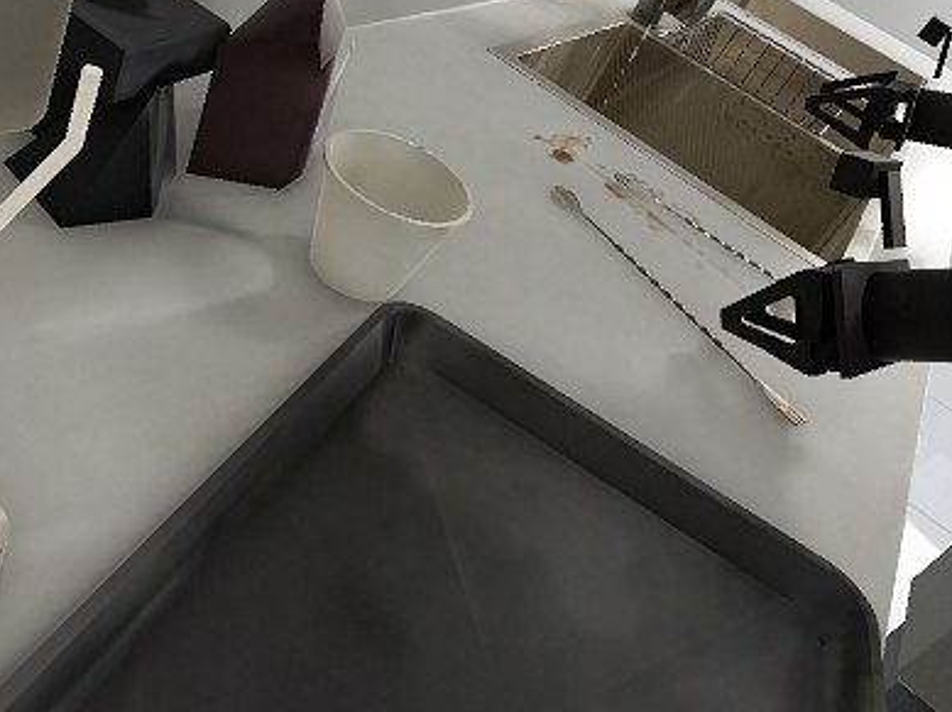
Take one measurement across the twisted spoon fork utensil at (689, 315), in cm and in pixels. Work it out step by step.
True size ≈ 26.3 cm
Edges: (556, 185), (801, 425)
Size in pixels = √((801 − 556)² + (425 − 185)²) = 343 px
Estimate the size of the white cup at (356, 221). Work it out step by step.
True size ≈ 10.2 cm
Edges: (312, 266), (428, 150)
Size in pixels = √((428 − 312)² + (266 − 150)²) = 164 px
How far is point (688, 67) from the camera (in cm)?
128.3
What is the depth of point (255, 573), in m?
0.385
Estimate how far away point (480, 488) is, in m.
0.476
